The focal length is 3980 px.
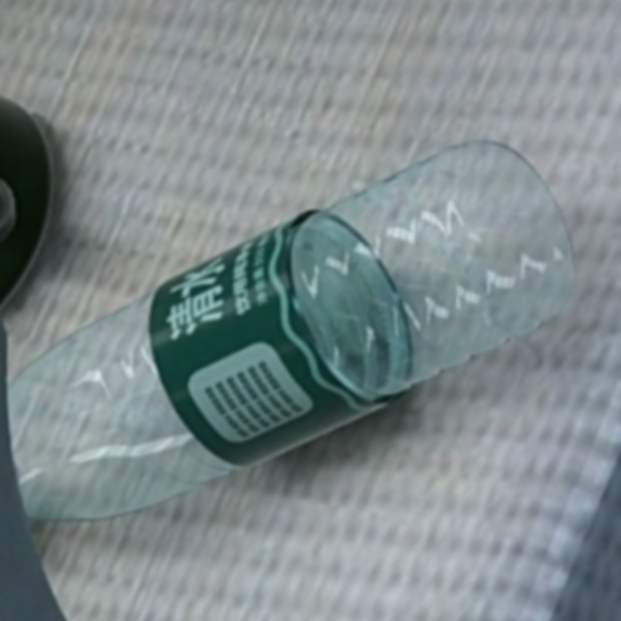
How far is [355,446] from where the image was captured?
3.900ft

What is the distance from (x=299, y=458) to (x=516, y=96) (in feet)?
0.421

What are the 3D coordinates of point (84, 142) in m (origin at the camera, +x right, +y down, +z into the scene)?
(-0.076, -0.056, 1.331)

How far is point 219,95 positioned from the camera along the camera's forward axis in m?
1.297

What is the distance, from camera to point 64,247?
4.311 ft

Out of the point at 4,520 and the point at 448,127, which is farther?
the point at 448,127

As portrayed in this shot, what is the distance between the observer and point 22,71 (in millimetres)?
1368

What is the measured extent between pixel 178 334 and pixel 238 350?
2.2cm

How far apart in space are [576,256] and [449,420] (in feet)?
0.200

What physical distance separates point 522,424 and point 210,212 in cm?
16.9

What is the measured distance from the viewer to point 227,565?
1201 mm

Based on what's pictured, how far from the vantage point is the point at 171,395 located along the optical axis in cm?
116.8

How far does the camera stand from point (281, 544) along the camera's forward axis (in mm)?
1191

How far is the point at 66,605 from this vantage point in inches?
48.77

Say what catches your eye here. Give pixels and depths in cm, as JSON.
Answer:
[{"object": "clear plastic water bottle", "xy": [191, 368], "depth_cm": 116.3}]

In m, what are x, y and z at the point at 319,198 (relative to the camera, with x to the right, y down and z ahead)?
(0.003, -0.035, 1.246)

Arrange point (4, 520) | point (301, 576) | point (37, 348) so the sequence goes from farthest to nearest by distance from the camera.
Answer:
point (37, 348) → point (301, 576) → point (4, 520)
